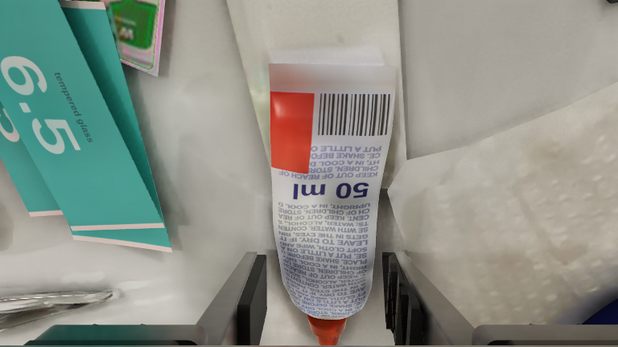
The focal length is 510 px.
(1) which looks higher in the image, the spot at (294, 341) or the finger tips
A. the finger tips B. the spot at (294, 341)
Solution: A.
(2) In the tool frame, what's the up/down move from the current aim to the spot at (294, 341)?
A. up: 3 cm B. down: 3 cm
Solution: B.
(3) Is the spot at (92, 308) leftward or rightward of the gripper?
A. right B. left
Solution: B.
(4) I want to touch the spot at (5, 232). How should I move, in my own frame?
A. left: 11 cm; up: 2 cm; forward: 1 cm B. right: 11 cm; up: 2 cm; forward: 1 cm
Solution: A.
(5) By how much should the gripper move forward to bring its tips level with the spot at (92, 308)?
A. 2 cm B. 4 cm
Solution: A.
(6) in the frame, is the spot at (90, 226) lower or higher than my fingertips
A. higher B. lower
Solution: A.
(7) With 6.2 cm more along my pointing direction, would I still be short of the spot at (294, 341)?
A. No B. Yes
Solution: A.
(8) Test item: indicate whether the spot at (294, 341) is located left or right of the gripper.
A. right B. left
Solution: B.
